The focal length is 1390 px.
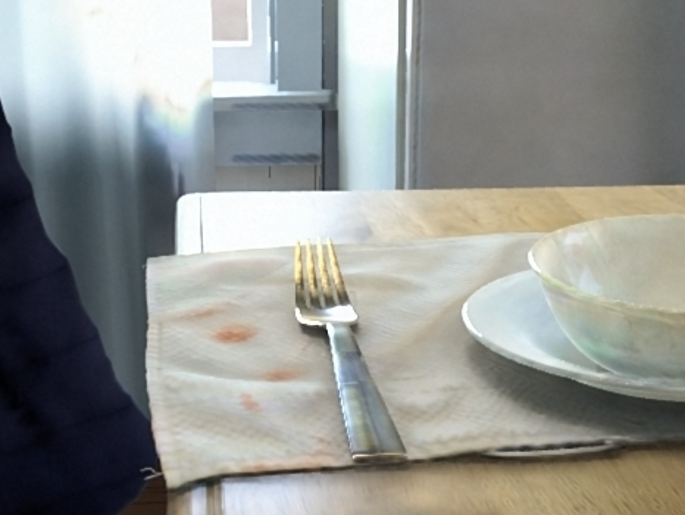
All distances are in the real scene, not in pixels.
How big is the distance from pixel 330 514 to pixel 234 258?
278 mm

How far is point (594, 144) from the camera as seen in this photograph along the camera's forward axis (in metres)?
1.754

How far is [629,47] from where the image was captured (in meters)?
1.724

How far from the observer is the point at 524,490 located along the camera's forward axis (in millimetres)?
476

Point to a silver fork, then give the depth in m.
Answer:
[368, 403], 0.525 m

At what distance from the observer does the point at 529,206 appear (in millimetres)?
843

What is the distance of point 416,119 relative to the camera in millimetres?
1723

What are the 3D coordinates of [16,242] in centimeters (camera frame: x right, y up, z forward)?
(-28.9, 1.3, 123.7)

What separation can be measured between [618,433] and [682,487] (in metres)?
0.041

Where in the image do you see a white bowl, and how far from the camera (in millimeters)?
(588, 274), 609 millimeters

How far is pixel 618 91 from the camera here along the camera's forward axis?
1.738 metres

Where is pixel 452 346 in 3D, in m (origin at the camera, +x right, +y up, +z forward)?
(0.047, -0.039, 0.601)

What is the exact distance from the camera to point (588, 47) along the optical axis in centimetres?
171.8

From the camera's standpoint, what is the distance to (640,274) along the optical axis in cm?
62.0
